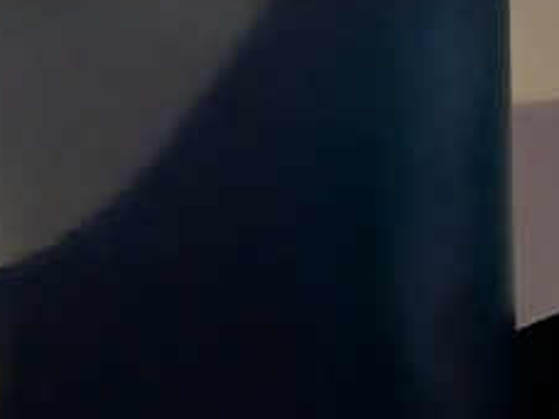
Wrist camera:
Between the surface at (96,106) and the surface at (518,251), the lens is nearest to the surface at (96,106).
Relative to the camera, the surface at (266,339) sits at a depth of 0.061 m.
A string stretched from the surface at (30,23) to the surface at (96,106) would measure 0.007 m.
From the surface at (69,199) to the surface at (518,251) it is 0.162 m.
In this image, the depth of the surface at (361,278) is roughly 0.061 m.
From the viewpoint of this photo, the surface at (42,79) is 0.064 m away.
